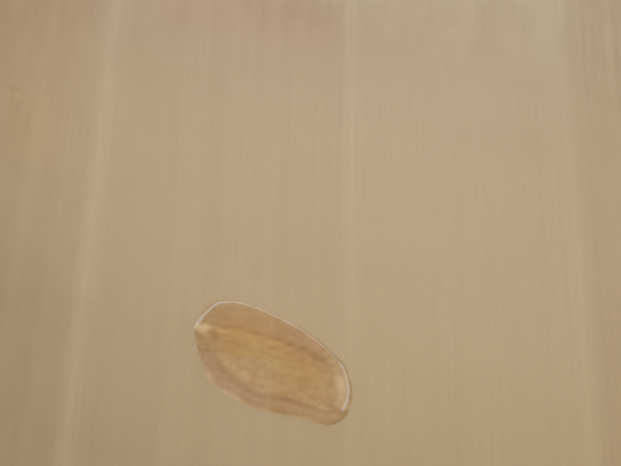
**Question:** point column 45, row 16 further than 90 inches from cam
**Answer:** no

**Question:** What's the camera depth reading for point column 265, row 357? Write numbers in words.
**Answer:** thirty-four inches

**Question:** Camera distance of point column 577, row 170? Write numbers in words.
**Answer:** thirty-eight inches

